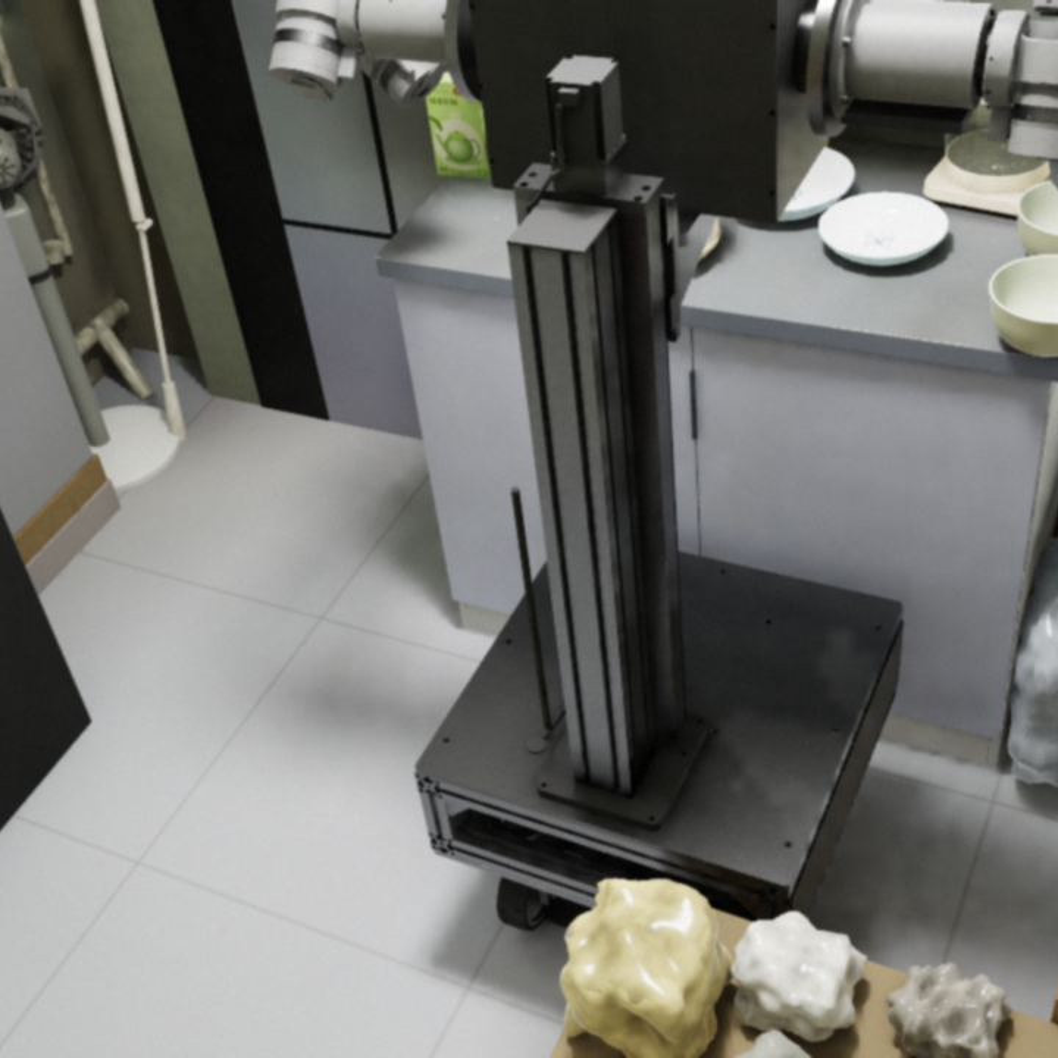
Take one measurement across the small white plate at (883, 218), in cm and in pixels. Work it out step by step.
Physical size ≈ 16.8 cm
Edges: (818, 229), (947, 229)
Size in the image = 947 - 818 = 129 px
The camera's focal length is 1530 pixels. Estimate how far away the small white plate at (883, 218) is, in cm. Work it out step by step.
Distance from the camera = focal length × physical size / size in the image = 1530 × 16.8 / 129 = 199.3 cm
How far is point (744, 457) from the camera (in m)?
2.214
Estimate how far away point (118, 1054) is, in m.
2.251
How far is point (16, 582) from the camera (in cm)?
250.8
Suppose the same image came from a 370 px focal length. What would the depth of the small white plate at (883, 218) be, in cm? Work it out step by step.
Distance from the camera = focal length × physical size / size in the image = 370 × 16.8 / 129 = 48.2 cm
